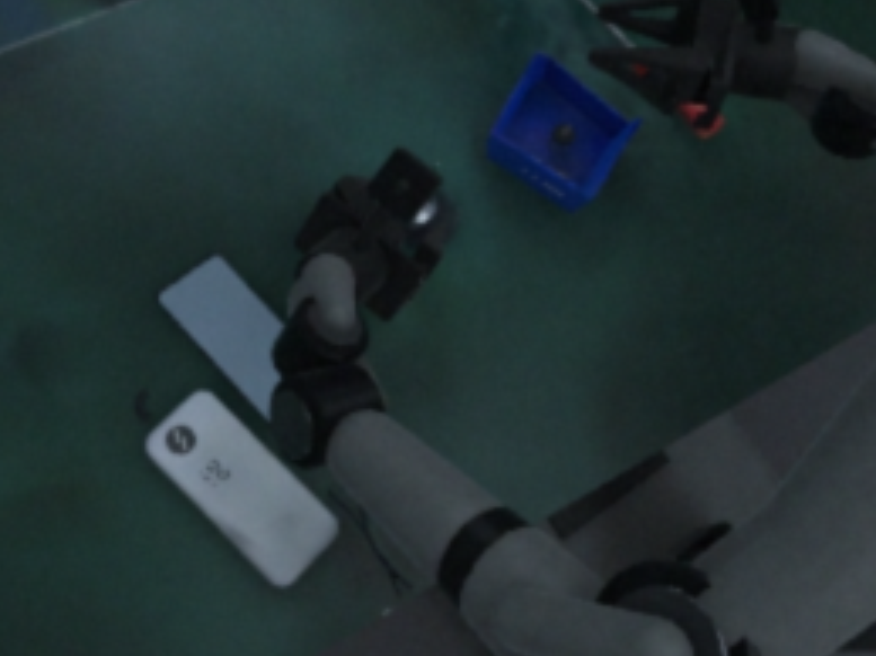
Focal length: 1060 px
### whats closer to the camera the blue parts bin at x=607, y=136 or the white power bank at x=272, y=505
the white power bank

### Looking at this photo, what's the depth of the phone at x=235, y=353?
approx. 878 mm

### How much length does the white power bank at x=272, y=505 have?
approx. 162 mm

### Ignore everything else; how wide is the blue parts bin at x=607, y=136?
approx. 114 mm

